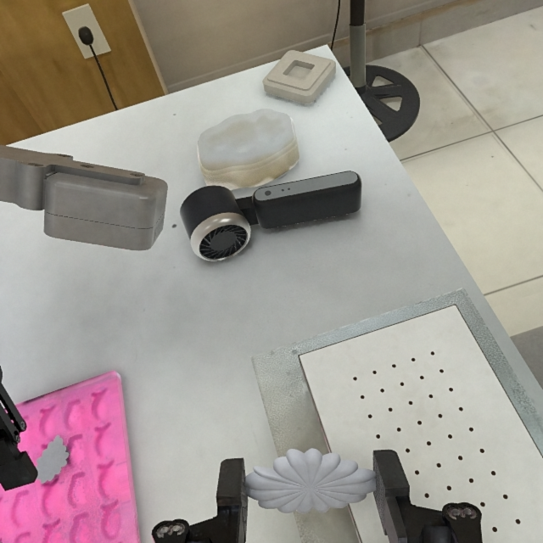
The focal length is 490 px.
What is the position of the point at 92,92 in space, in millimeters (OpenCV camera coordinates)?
(-509, -512, 1407)

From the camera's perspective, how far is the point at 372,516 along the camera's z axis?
216 mm

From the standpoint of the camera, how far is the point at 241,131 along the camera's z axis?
1.733 feet

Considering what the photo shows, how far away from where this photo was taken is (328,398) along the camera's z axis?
0.809 feet

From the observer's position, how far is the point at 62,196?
186 millimetres

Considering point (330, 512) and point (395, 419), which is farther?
point (330, 512)

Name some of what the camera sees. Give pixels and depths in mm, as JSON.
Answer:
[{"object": "scalloped oval ornament", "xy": [305, 484], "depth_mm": 162}, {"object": "cream scalloped block", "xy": [229, 159], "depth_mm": 508}, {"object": "black handheld fan", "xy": [205, 219], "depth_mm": 442}]

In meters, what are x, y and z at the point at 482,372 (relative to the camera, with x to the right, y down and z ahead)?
(0.103, 0.050, 0.242)

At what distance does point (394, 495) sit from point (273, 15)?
1.676 m

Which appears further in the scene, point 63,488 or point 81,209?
point 63,488

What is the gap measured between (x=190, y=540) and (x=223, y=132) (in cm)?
45.3

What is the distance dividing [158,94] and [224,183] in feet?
3.551

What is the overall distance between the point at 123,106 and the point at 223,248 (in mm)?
1174

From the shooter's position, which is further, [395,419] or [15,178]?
[395,419]

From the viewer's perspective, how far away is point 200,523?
146 mm

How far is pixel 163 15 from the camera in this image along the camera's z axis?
147.3 centimetres

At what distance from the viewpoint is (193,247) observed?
0.454 metres

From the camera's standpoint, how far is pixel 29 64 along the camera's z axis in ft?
4.258
